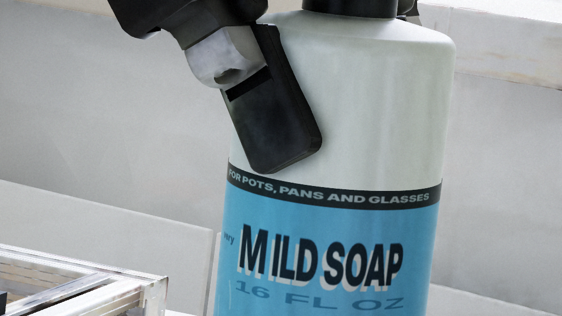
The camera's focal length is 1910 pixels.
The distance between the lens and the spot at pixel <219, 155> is 7 ft.
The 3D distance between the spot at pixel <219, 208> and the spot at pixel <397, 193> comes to 5 ft.
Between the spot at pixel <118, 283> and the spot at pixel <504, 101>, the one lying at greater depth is the spot at pixel <504, 101>.
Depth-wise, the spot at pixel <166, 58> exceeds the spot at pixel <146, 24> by 5 ft.
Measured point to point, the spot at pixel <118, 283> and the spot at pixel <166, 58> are 3 ft apart.
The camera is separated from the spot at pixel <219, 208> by 7 ft.
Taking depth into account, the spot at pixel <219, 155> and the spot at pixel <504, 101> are 1 ft apart.
